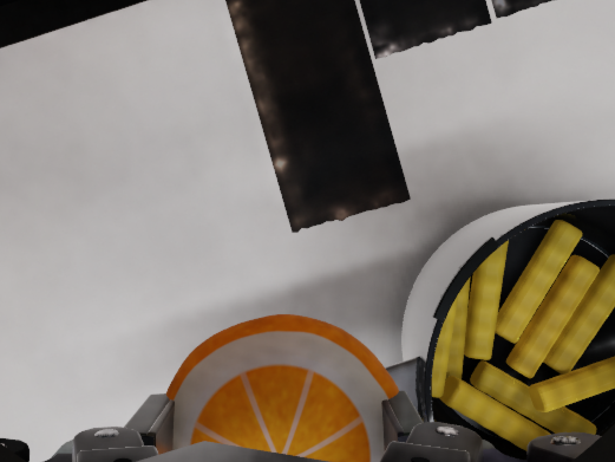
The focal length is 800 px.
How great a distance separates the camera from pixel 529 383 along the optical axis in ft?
1.066

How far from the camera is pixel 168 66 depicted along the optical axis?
31.7cm

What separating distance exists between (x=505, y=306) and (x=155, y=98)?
0.162 meters

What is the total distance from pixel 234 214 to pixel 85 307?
0.071 m

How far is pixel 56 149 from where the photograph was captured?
31.8cm

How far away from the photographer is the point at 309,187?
1.053 feet

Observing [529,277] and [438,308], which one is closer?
[438,308]

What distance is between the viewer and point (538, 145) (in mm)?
323

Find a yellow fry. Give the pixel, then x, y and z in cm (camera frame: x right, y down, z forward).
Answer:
(577, 280), at (10.5, 1.9, 31.2)

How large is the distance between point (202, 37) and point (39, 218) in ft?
0.321

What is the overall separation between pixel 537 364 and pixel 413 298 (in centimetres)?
5.8

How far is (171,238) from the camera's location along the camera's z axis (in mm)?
321

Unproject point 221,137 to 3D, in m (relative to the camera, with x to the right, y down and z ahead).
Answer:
(-0.035, -0.038, 0.319)

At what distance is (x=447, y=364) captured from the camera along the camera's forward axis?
0.312m

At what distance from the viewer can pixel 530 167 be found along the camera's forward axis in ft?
1.059

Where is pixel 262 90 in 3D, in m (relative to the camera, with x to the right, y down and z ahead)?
(-0.018, -0.056, 0.318)

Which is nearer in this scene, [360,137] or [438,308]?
[438,308]
